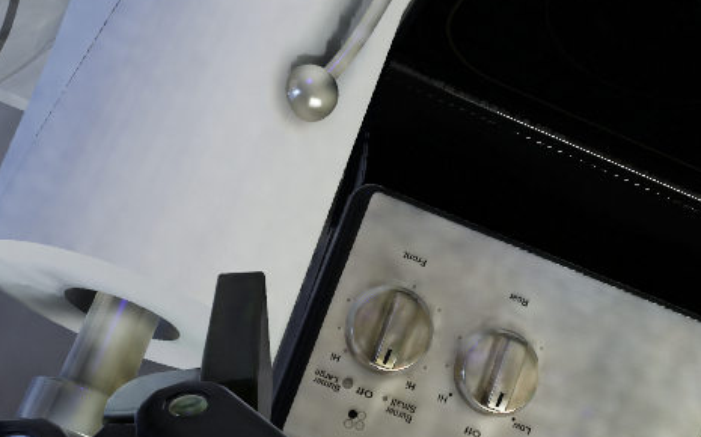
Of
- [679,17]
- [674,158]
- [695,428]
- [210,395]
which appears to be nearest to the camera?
[210,395]

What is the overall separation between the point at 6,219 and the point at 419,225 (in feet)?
1.075

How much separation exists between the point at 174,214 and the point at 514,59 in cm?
39.7

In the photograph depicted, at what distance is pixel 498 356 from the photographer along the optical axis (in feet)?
1.872

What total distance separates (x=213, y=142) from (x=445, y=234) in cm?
31.0

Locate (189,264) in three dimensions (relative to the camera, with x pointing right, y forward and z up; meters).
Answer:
(-0.046, 0.285, -0.013)

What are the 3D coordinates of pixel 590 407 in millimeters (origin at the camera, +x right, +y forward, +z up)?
(143, 591, -113)

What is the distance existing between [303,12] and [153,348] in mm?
130

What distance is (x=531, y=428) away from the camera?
58.5 cm

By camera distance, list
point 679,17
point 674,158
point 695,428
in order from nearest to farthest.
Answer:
point 679,17
point 695,428
point 674,158

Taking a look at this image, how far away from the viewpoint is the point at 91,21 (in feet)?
1.093

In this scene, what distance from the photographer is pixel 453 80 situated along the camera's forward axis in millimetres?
672

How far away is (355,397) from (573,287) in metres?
0.148

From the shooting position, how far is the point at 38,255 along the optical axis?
0.961 ft

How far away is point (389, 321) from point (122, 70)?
0.931 ft

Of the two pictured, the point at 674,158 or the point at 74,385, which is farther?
the point at 674,158

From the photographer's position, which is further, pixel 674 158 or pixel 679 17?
pixel 674 158

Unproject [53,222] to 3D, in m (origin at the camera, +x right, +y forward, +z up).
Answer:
(-0.085, 0.285, -0.001)

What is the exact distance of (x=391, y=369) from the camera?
56.5 centimetres

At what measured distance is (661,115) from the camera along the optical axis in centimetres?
64.3

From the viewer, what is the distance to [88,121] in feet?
0.987

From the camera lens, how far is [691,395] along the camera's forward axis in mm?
602
